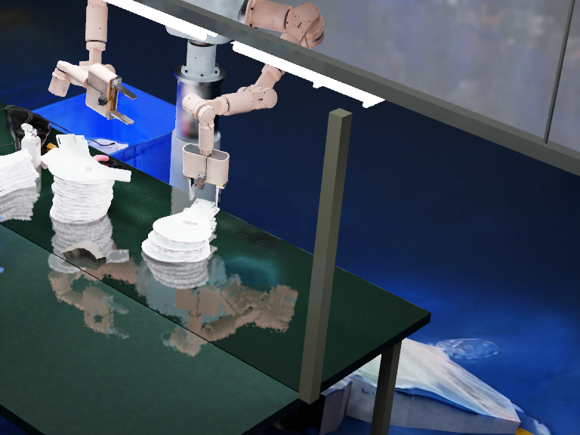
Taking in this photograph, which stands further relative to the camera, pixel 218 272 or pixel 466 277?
pixel 466 277

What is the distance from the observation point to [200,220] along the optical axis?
13.841 feet

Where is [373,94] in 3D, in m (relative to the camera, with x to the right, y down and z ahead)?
(0.220, -0.324, 3.488)

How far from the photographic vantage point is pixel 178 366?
364.1 centimetres

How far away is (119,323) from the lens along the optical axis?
3804 mm

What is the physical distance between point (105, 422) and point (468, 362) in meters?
2.085

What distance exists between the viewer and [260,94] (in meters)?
4.247

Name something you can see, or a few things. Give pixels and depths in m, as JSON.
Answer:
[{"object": "jagged scrap", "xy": [94, 254], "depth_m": 4.080}]

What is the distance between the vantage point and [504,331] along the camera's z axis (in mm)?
5338

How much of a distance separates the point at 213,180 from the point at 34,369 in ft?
3.059

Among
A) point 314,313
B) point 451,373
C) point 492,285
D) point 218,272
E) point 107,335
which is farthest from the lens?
point 492,285

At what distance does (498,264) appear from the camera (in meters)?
5.821

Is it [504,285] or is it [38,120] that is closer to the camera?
[38,120]

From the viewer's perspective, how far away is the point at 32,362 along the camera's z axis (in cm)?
359.8

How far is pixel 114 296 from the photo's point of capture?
3930 millimetres

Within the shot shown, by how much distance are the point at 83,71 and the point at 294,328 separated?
3.678 feet

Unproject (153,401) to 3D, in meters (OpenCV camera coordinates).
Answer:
(-0.360, 0.485, 3.492)

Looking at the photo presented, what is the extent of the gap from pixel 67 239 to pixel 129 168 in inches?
21.80
